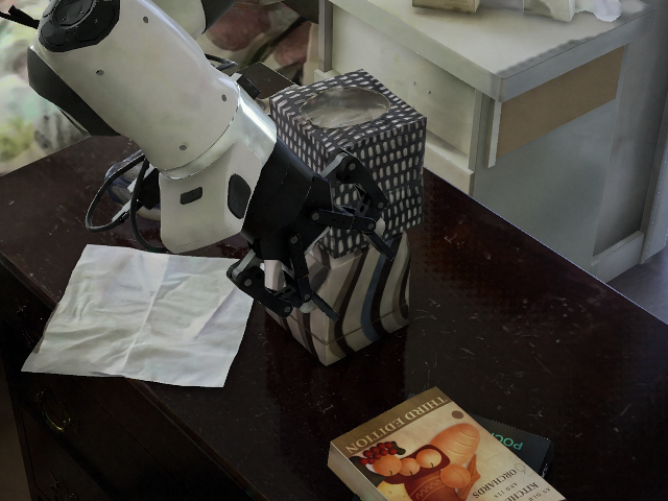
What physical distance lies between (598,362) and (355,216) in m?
0.438

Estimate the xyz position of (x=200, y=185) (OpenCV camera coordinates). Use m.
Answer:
(-0.097, -0.047, 0.976)

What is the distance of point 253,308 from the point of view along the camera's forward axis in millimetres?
1472

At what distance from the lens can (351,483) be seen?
1237 millimetres

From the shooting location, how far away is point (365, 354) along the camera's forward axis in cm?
141.9

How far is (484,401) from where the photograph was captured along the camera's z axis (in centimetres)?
136.8

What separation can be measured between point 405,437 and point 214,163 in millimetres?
396

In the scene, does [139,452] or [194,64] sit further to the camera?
[139,452]

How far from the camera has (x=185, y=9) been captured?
1015 mm

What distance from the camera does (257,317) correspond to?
4.793 ft

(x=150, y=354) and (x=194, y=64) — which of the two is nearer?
(x=194, y=64)

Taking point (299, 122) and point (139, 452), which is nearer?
point (299, 122)

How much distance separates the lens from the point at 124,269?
59.59 inches

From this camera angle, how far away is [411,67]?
2.223 m

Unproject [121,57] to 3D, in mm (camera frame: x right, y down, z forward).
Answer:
(-144, -131, 911)

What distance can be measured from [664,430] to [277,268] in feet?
1.394

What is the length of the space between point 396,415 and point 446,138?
1.020 metres

